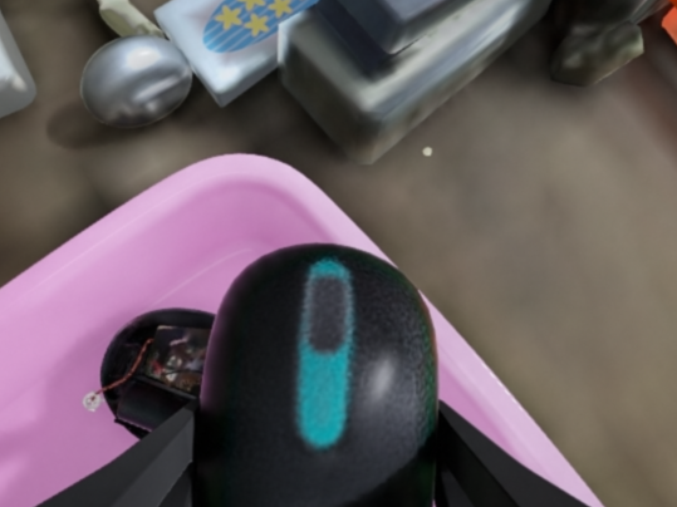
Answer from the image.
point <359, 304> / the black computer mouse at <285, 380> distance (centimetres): 2
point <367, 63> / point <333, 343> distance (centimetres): 12
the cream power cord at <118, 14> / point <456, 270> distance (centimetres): 20
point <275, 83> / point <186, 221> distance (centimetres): 9
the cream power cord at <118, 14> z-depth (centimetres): 21
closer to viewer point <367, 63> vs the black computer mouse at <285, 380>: black computer mouse at <285, 380>
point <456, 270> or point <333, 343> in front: point <333, 343>
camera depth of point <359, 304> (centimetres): 9
